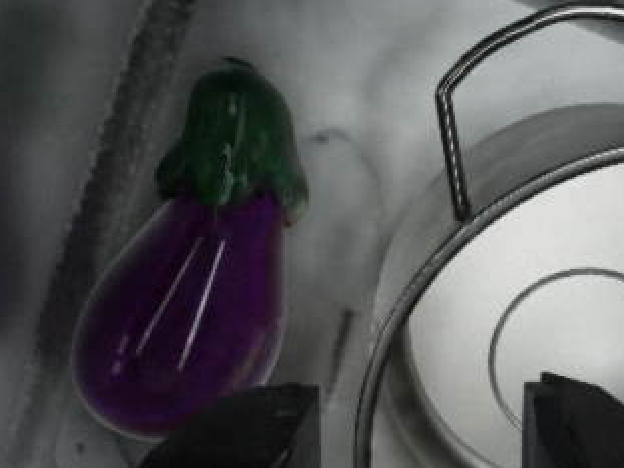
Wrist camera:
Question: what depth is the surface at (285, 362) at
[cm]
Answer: 21.8 centimetres.

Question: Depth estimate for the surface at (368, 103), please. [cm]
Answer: 20.4 centimetres.

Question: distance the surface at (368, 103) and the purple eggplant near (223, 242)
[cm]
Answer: 4.0 centimetres.

